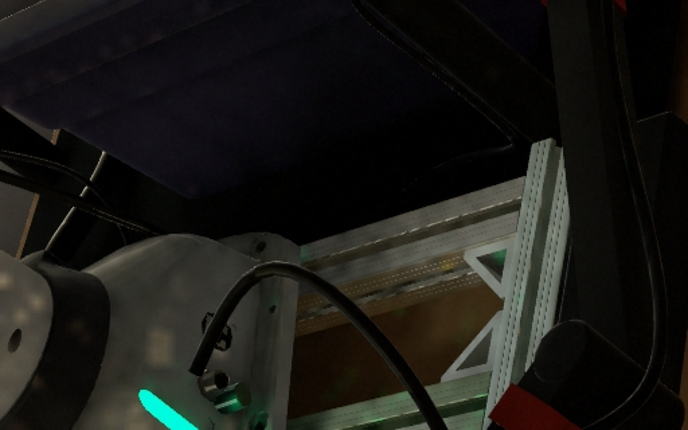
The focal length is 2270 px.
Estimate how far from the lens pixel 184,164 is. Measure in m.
Pixel 184,164 is at a depth of 1.48 meters.

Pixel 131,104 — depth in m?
The range from the camera to pixel 131,104 is 1.41 meters.

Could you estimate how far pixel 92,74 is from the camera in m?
Looking through the camera, pixel 92,74 is about 1.38 meters away.

